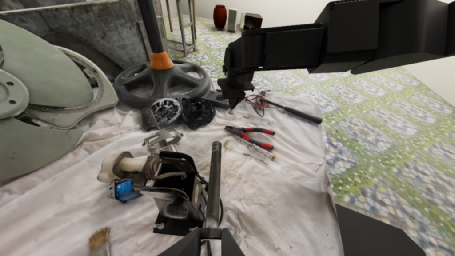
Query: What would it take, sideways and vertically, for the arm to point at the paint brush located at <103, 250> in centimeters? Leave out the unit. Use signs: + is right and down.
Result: -20.9, 14.3
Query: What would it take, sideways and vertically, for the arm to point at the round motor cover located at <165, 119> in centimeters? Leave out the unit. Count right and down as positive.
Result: -20.3, -11.0
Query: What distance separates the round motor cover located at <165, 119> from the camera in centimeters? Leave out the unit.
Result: 45.2
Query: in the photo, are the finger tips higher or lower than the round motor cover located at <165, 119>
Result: lower
